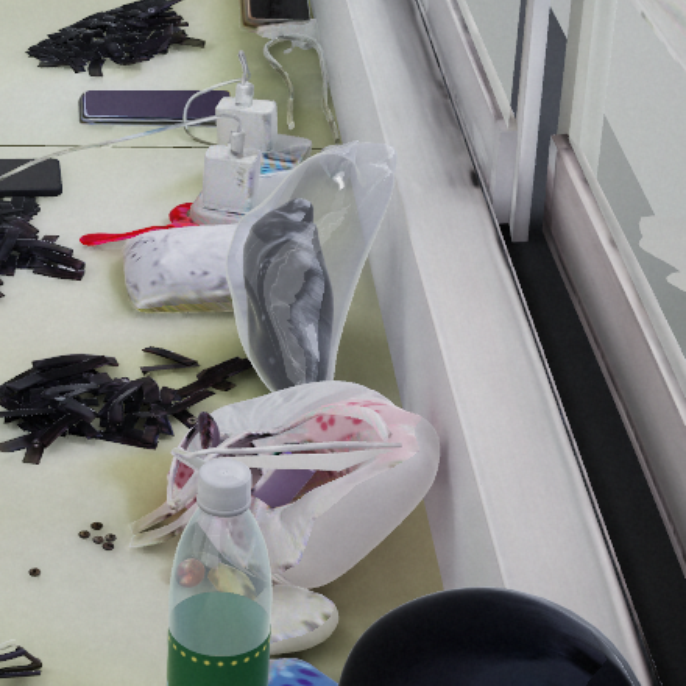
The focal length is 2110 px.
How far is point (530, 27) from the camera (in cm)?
168.2
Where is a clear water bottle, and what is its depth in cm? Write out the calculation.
Pixel: (200, 594)
Edge pixels: (168, 595), (272, 599)
Span in the image = sqrt((272 - 168)^2 + (599 - 595)^2) = 104 px
Physical span ≈ 6.4 cm
Distance = focal length * physical span / span in the image = 2110 * 6.4 / 104 = 129.8 cm
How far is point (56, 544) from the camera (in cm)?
157.5
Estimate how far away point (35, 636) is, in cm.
147.9
